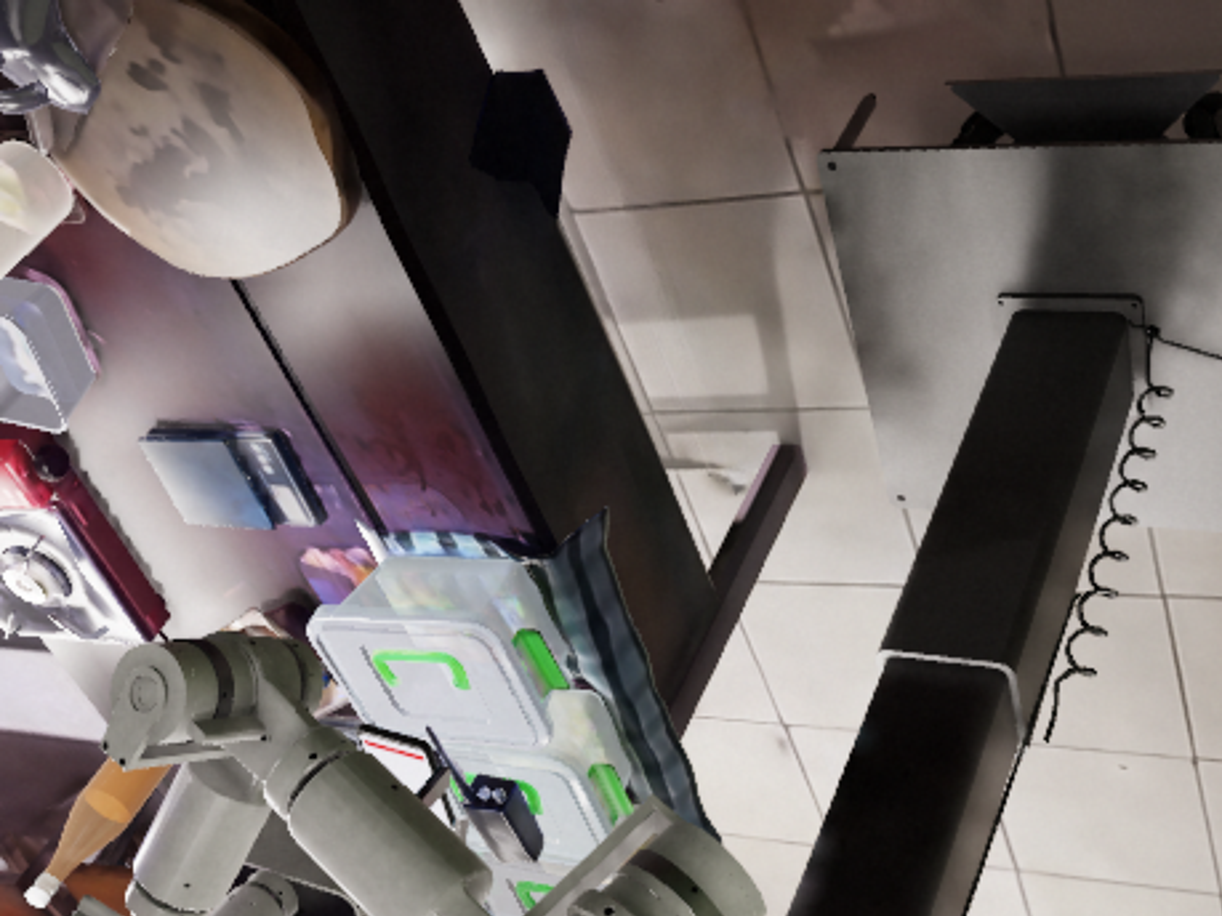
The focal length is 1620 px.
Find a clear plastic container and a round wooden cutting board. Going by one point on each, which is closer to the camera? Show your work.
Clear plastic container: pixel (507, 587), depth: about 164.1 cm
Round wooden cutting board: pixel (254, 198), depth: about 142.1 cm
Comparison: 142.1 < 164.1
Answer: round wooden cutting board
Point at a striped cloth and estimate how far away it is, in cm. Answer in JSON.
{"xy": [600, 587], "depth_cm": 173.5}
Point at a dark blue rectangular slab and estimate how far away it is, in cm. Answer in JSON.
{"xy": [219, 469], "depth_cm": 173.9}
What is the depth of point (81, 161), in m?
1.472
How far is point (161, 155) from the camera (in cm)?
142.8
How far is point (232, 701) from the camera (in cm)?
106.3
